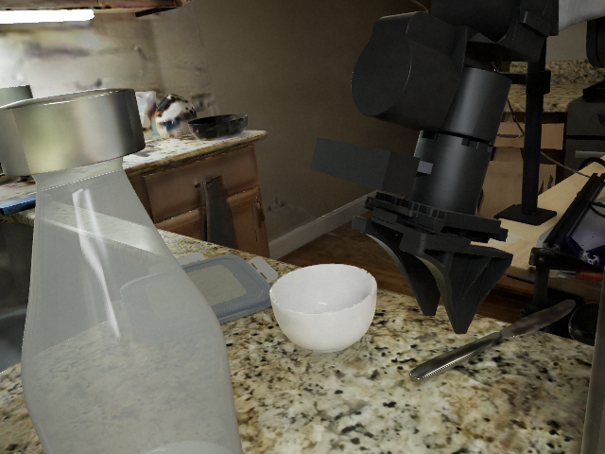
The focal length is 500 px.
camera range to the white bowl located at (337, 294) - 55.1 cm
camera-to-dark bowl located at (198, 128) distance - 178.5 cm
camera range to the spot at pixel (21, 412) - 45.3 cm
